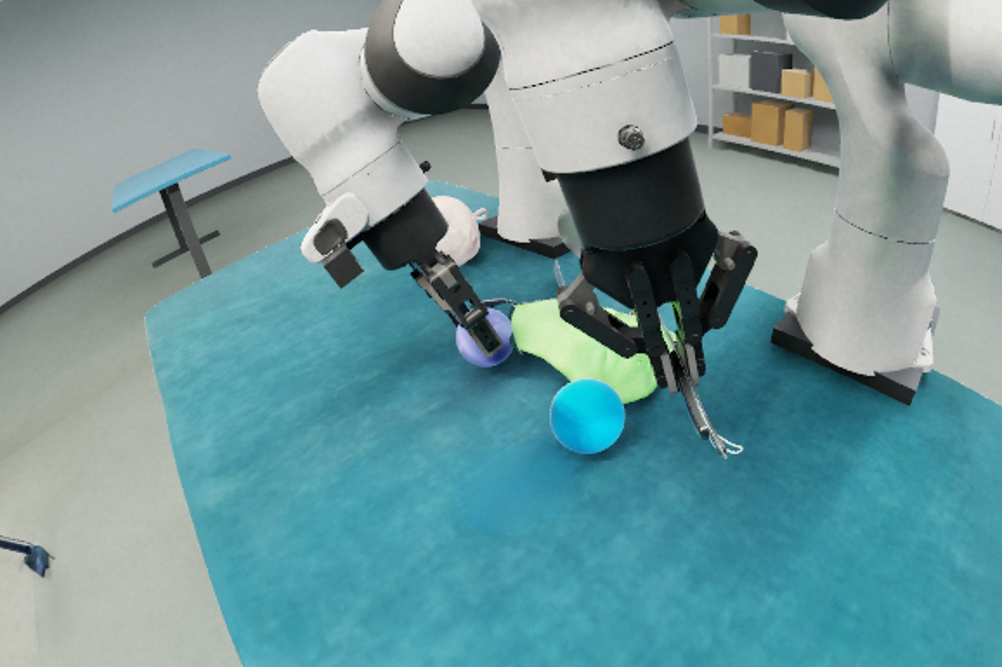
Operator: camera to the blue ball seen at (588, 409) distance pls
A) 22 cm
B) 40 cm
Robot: B)
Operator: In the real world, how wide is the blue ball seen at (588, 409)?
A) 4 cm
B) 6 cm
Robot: B)
